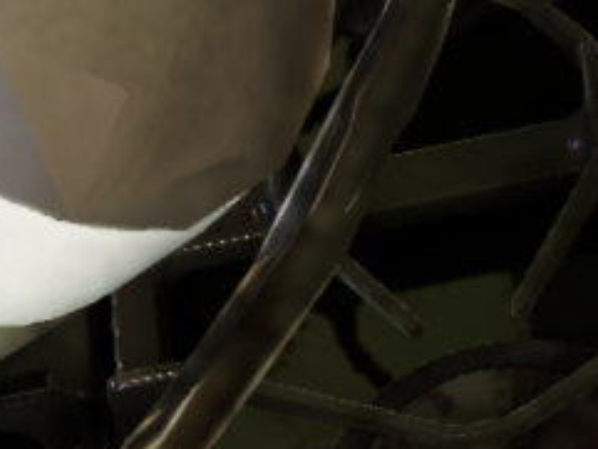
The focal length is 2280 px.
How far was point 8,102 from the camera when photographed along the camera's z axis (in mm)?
232

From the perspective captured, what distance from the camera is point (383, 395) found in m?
0.71

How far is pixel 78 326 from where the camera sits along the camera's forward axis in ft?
2.37

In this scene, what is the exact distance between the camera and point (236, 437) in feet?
2.37

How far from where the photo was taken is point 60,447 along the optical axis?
2.286 ft

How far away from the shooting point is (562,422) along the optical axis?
670mm

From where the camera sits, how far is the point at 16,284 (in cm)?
25.3
